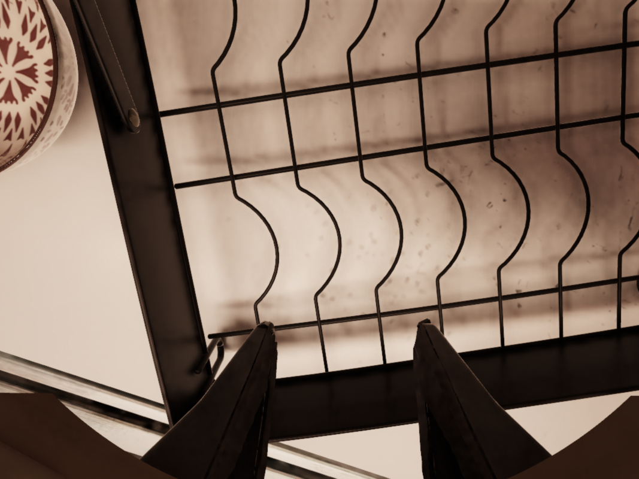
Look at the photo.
Prompt: distance camera the black dish rack located at column 587, row 366
Tell me briefly.
Response: Roughly 19.2 cm from the viewpoint.

Prompt: Could you figure out which of the spot at pixel column 557, row 317 and the spot at pixel column 526, row 3 is farther away? Tell me briefly.
Response: The spot at pixel column 557, row 317 sits farther back.

Prompt: What's the camera's distance to the spot at pixel column 585, row 40? Tell me briefly.
Response: I'd say 20.8 cm.

Prompt: From this vantage point, how far off is the spot at pixel column 542, row 318? Tell me briefly.
Response: It's roughly 24.1 cm from the lens.

Prompt: How far is the black dish rack located at column 587, row 366 from the spot at pixel column 118, row 71? Tell me briefly.
Response: Roughly 26.3 cm.

Prompt: For this image, is the camera closer to the spot at pixel column 244, row 277 or not, when compared with the spot at pixel column 118, row 71? True or false?
Response: False.

Prompt: Depth reading at the spot at pixel column 241, row 203? Tell me briefly.
Response: Close to 23.4 cm.

Prompt: Find the distance between the spot at pixel column 542, row 318 and the spot at pixel column 241, row 203. Tell me briefly.
Response: That's roughly 20.8 cm.

